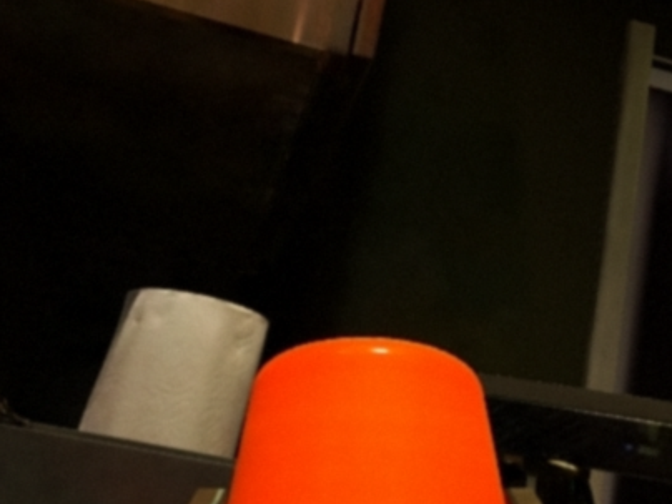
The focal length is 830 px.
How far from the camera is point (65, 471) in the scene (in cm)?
49.6

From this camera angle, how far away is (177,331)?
0.700m

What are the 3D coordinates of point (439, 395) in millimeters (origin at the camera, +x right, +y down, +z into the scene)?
(23, 31, 178)

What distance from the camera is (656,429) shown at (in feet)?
1.212

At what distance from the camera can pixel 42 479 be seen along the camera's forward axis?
49.4 centimetres

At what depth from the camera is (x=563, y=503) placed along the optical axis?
0.389 metres

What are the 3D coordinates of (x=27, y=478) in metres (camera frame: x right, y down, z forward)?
(-0.182, 0.135, 0.494)

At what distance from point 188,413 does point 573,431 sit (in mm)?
385

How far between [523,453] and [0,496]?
308mm

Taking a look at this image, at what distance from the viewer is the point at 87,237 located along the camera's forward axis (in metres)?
1.559

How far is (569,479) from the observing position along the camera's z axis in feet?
1.286

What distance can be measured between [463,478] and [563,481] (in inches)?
9.64

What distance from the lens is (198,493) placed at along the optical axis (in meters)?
0.190

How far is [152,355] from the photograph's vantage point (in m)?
0.695

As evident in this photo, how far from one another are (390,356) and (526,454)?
0.242 meters

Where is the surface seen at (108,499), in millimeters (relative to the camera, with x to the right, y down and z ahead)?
(-136, 150, 497)
